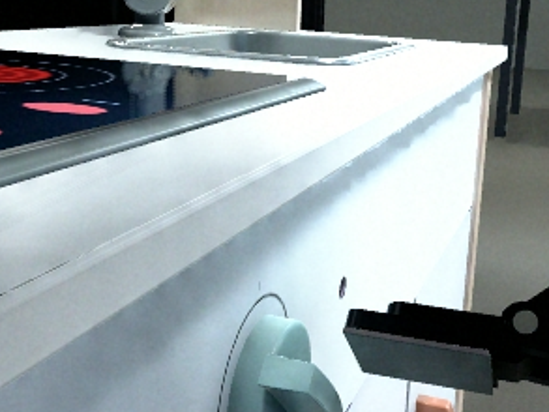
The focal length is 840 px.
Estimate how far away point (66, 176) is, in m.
0.164
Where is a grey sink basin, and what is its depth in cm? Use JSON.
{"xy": [285, 42], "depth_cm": 60.7}
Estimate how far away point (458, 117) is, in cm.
53.6
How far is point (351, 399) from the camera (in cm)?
33.7
